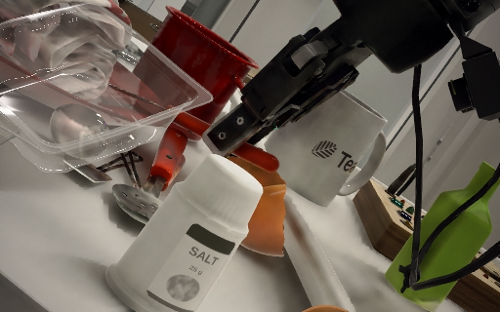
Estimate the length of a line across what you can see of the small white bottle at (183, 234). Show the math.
Actual size ≈ 3.8 cm
Edges: (154, 212), (224, 267)
Size in pixels = √((224 − 154)² + (267 − 212)²) = 89 px
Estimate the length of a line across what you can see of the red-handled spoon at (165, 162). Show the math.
Actual size ≈ 1.5 cm
Edges: (154, 158), (175, 167)
Size in pixels = √((175 − 154)² + (167 − 158)²) = 23 px
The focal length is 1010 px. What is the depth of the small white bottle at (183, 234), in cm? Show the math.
Distance = focal length × actual size / size in pixels = 1010 × 3.8 / 89 = 43.1 cm
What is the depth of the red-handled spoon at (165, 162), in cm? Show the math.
Distance = focal length × actual size / size in pixels = 1010 × 1.5 / 23 = 65.9 cm
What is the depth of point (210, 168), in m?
0.43
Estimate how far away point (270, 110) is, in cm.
64.0
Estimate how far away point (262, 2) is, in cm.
212.9
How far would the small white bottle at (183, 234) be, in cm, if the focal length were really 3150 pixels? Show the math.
Distance = focal length × actual size / size in pixels = 3150 × 3.8 / 89 = 134.5 cm
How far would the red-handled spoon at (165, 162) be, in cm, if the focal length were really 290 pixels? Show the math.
Distance = focal length × actual size / size in pixels = 290 × 1.5 / 23 = 18.9 cm
